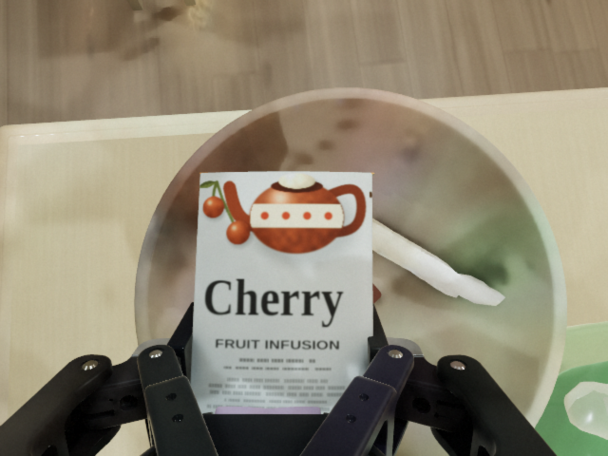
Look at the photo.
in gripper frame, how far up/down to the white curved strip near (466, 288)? 45 millimeters down
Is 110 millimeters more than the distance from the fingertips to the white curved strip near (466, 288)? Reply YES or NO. NO
